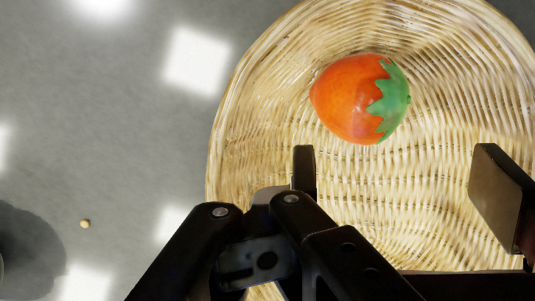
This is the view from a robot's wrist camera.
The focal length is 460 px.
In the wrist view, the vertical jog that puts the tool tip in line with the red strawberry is 0.02 meters up.
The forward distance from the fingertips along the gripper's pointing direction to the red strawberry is 0.05 meters.
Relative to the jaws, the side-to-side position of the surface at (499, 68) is 0.05 meters right.
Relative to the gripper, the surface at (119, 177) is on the left.
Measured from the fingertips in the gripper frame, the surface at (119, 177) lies 0.14 meters left, 0.06 meters down and 0.09 meters forward.
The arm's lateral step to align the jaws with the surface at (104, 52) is 0.14 meters left.
